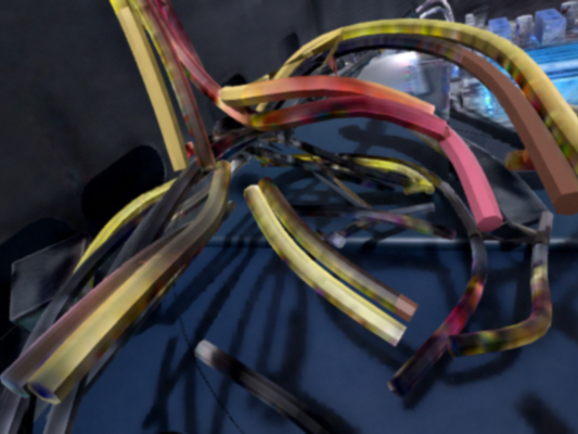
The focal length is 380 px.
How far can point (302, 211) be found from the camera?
8.1cm

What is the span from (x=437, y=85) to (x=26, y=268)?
0.564ft

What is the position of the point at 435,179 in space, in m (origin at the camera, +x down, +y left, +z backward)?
(-0.010, -0.041, -0.103)

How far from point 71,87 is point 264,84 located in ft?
0.214

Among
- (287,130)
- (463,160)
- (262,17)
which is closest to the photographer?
(463,160)

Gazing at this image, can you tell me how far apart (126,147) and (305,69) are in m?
0.061

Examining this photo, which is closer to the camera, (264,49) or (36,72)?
(36,72)

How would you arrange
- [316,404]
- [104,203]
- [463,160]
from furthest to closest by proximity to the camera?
[104,203] → [316,404] → [463,160]

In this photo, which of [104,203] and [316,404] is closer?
[316,404]

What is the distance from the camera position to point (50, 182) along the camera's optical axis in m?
0.088

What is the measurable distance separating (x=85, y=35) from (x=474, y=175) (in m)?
0.098

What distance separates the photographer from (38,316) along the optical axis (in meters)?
0.075

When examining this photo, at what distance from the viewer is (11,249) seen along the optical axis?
0.173 meters

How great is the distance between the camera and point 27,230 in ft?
0.589

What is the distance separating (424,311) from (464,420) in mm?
23

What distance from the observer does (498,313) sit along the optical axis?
0.073 meters

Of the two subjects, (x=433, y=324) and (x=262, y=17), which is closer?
(x=433, y=324)

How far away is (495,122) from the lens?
11.7 cm

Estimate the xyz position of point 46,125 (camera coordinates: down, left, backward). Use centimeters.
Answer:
(-2.0, 5.3, -8.7)

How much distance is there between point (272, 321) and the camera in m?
0.088

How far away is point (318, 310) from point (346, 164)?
3.9 centimetres

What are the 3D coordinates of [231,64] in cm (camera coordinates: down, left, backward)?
(-6.1, 2.3, -15.4)

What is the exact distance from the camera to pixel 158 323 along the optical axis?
3.84 inches
